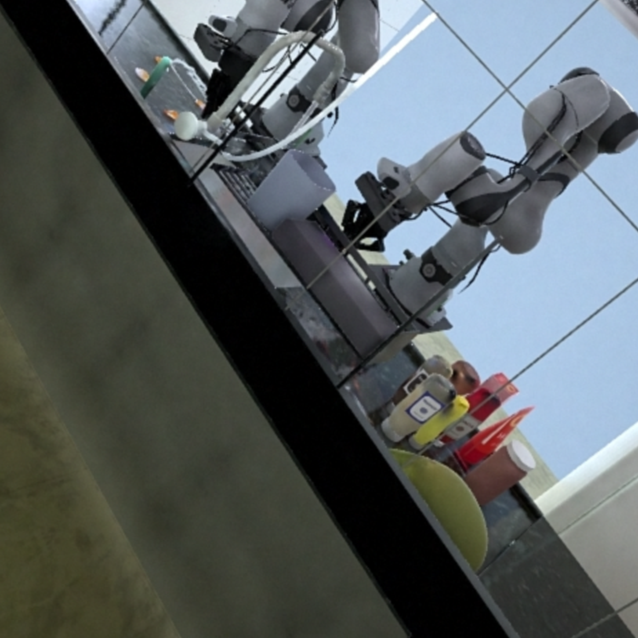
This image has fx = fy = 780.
Q1. How far is it from the grey dish rack at (380, 355) over to the point at (53, 105)?
[A] 0.78 metres
[B] 1.55 metres
[C] 3.08 metres
A1. B

Q2. How far is it from the pale squeeze bottle at (434, 392) over to the point at (553, 626)?
[A] 0.76 metres
[B] 0.47 metres
A2. B

Q3. How far is it from the point at (604, 137) over to the point at (249, 254)?
[A] 0.85 metres
[B] 1.76 metres
A3. A

Q4. How far is it from the point at (362, 318) over to the point at (467, 472)?
[A] 0.58 metres
[B] 0.98 metres
[C] 1.65 metres
A4. A

Q5. how far away is the grey dish rack at (380, 355) from the camera in this shot
[A] 1.22 metres
[B] 0.57 metres
[C] 0.27 metres
A5. A

